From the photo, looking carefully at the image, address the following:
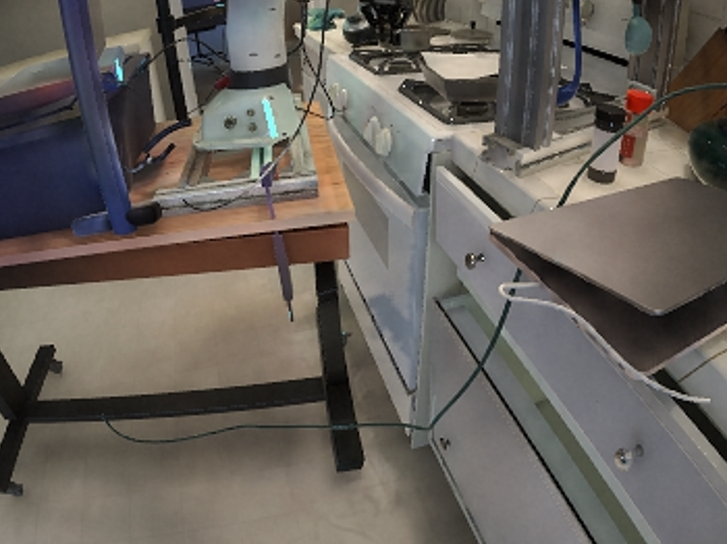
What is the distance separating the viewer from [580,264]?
428 millimetres

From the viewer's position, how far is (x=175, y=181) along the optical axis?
902 mm

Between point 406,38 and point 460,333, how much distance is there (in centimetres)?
77.9

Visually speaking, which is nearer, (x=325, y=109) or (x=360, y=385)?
(x=360, y=385)

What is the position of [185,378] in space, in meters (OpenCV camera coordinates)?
(-0.596, 0.367, 1.612)

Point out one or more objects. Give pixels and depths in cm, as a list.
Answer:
- grey laptop (711, 241): 42.8 cm

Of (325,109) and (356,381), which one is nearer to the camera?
(356,381)

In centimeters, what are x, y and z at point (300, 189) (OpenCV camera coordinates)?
(-10.4, -13.4, 81.6)

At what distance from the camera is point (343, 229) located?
804 millimetres

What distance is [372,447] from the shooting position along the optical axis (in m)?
1.387

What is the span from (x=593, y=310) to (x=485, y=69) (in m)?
0.670

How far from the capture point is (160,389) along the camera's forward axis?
1.572 m

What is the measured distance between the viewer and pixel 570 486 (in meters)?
0.654

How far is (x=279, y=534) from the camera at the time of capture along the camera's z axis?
3.824 ft

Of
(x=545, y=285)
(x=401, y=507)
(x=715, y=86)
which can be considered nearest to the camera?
(x=545, y=285)

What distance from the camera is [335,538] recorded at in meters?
1.157

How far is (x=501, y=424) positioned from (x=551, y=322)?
28.2 cm

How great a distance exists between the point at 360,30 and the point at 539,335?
122.8cm
